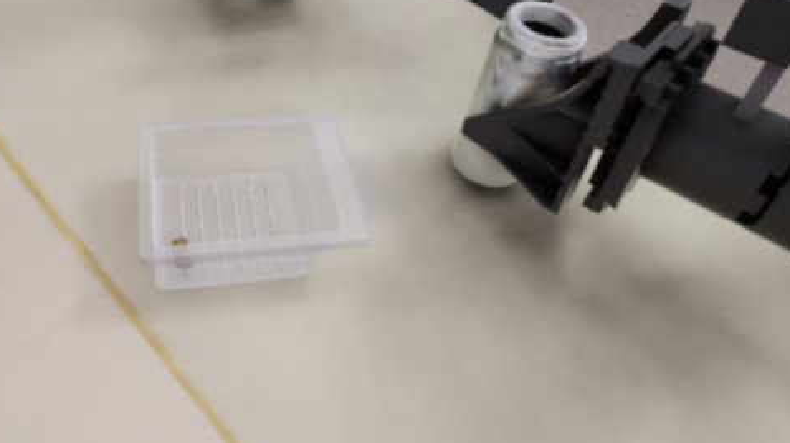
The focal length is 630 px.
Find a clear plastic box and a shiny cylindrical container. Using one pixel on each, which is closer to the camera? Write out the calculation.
Clear plastic box: at (247, 190), depth ≈ 38.8 cm
Shiny cylindrical container: at (528, 37), depth ≈ 33.8 cm
Compare the depths: 33.8 < 38.8
Answer: shiny cylindrical container
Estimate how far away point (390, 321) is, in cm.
33.9
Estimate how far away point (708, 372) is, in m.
0.343
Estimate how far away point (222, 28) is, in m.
0.505
